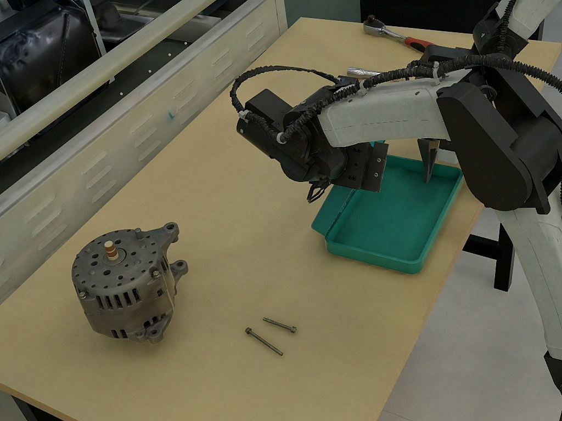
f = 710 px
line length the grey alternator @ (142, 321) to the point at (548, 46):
108.8 cm
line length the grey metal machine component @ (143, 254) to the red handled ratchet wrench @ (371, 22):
95.5 cm
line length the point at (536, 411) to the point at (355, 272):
87.0 cm
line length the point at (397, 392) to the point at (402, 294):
81.5 cm
